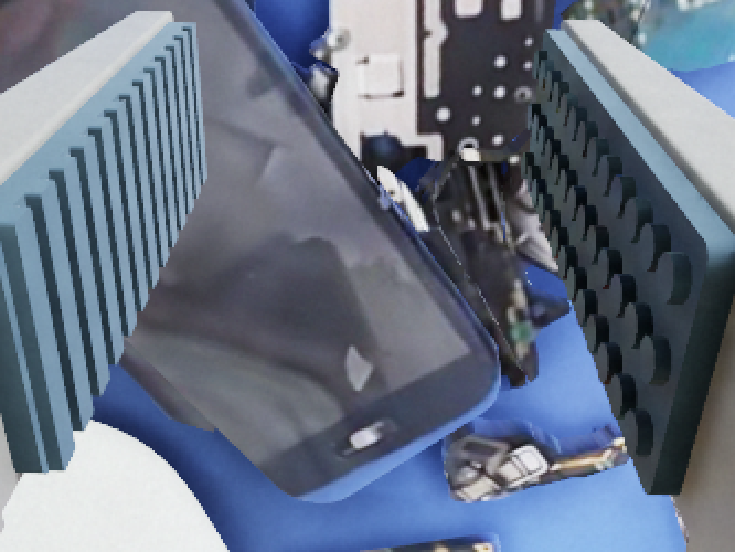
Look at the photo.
Please report the distance between the lens and the point at x=561, y=188. Give it in inches. Return JSON.
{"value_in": 3}
Please determine how far apart the point at x=80, y=502 and the point at x=371, y=122 are. Give it in inches. Return JSON.
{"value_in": 4}
What's the distance between the point at x=199, y=263 and the point at x=84, y=500? Give it in inches. Return JSON.
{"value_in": 2}
How far off is the point at x=561, y=188 from the point at x=307, y=98? Give it in inches. Return JSON.
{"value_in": 4}
The point at x=199, y=263 — depth? Give it in inches. Return JSON.
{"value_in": 7}
